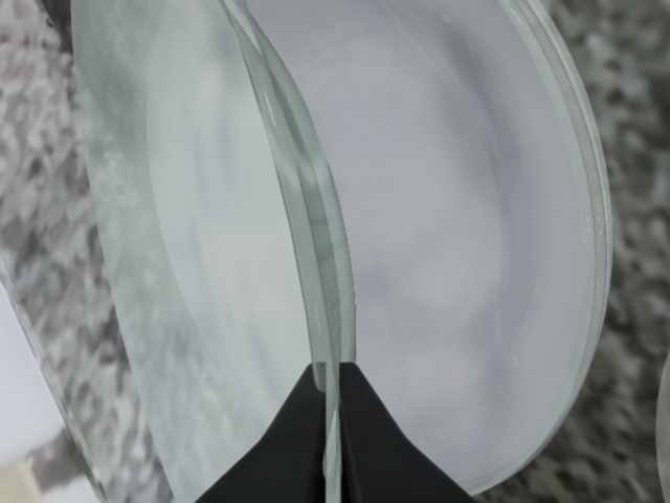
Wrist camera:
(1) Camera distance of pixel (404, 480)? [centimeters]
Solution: ~6.9 cm
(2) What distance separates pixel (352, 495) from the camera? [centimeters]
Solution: ~7.9 cm
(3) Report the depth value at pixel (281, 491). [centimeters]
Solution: ~6.6 cm
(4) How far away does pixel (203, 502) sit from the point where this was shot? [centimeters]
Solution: ~6.4 cm
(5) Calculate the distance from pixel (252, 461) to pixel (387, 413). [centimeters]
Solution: ~2.3 cm
